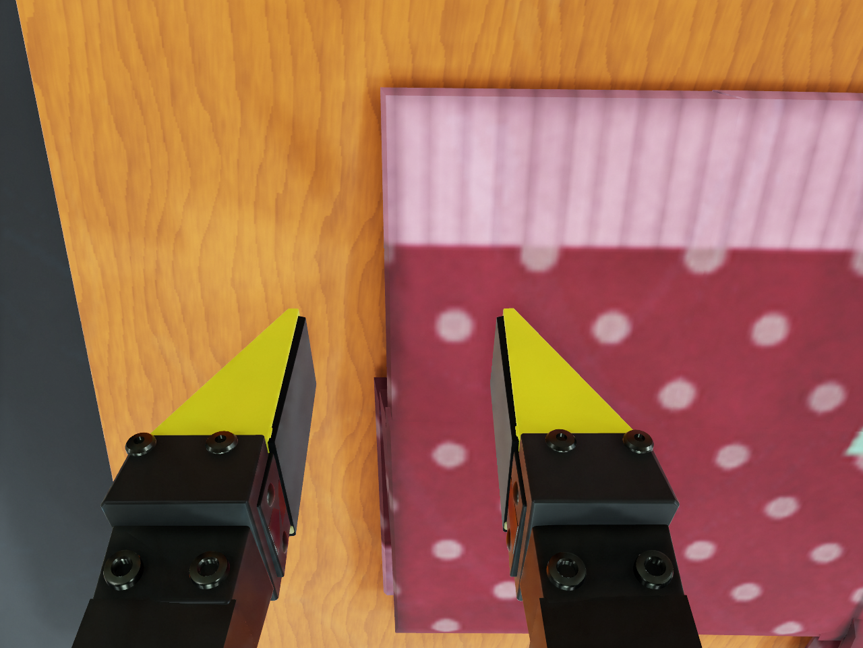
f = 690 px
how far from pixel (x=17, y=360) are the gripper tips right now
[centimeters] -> 20.8cm
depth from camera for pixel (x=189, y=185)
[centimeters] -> 15.1cm
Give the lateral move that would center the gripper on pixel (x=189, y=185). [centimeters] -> Left 5.0cm
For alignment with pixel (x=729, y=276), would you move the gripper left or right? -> Right
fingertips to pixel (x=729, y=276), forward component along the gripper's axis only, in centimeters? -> 2.3cm
